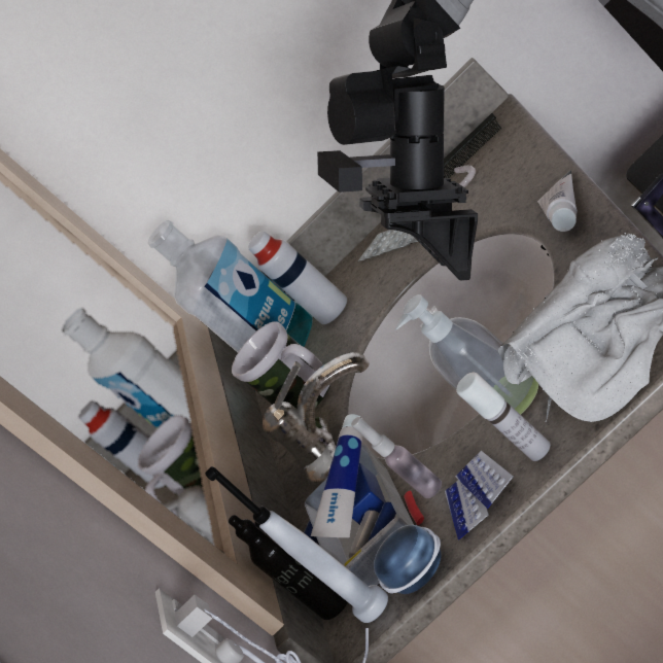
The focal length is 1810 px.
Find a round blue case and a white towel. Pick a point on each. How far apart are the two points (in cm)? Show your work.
Round blue case: at (411, 572), depth ≈ 194.0 cm
White towel: at (633, 303), depth ≈ 192.9 cm
Offset in the image plane ≈ 37.2 cm
Depth offset = 194.0 − 192.9 = 1.1 cm
Total distance = √(offset in the image plane² + depth offset²) = √(37.2² + 1.1²) = 37.2 cm
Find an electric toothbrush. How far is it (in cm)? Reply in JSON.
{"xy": [375, 601], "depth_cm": 197.9}
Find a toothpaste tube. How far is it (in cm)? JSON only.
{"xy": [346, 470], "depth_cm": 213.5}
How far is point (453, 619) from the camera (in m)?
1.987
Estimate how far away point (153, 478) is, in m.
2.024
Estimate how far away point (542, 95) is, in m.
2.684
